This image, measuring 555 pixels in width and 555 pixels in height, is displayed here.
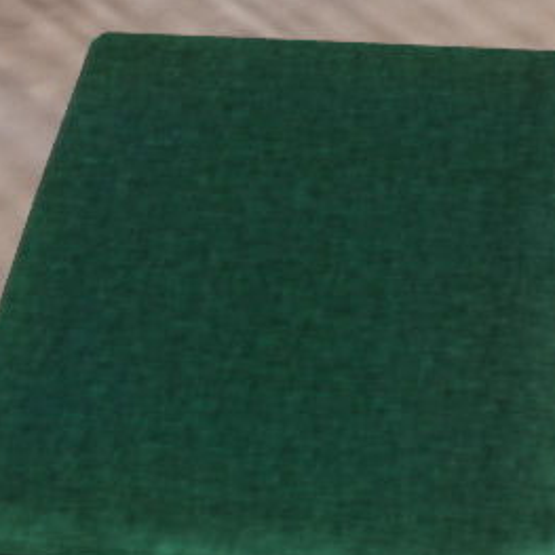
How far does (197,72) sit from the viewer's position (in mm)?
406

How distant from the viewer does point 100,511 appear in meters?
0.34

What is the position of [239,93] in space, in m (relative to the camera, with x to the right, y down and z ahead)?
(-0.004, -0.021, 0.402)

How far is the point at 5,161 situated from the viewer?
44.9 centimetres

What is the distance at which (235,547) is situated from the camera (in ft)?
1.10

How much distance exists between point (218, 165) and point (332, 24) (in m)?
0.09

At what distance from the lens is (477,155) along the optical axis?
390 millimetres

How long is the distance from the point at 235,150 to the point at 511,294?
4.1cm

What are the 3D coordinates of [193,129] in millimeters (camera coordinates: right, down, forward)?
(-10, -17, 396)

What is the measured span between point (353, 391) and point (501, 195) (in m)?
0.04

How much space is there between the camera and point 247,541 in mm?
337

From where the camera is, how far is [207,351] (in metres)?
0.36

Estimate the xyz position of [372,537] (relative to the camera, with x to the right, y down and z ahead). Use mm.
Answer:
(9, 25, 337)

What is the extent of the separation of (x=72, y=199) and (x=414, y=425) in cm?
5.6

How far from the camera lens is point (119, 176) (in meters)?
0.39

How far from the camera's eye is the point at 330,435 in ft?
1.15
